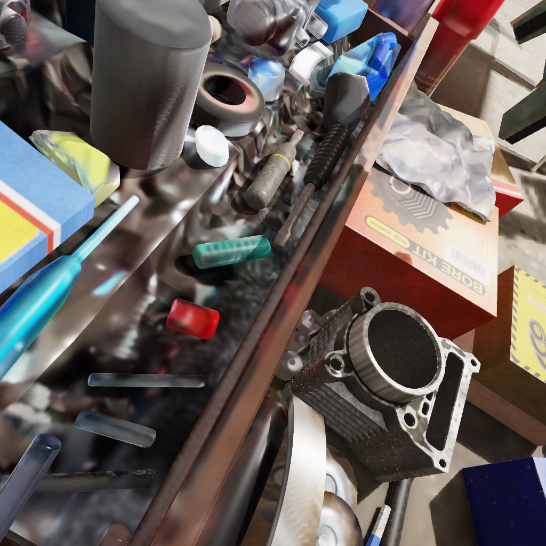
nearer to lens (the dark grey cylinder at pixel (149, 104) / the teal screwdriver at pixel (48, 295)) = The teal screwdriver.
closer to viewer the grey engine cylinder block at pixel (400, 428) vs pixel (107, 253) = Pixel (107, 253).
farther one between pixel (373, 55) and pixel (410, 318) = Pixel (373, 55).
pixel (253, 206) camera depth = 304 mm.
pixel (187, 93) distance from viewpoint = 231 mm.
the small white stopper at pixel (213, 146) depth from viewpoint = 285 mm.
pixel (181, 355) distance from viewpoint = 234 mm.
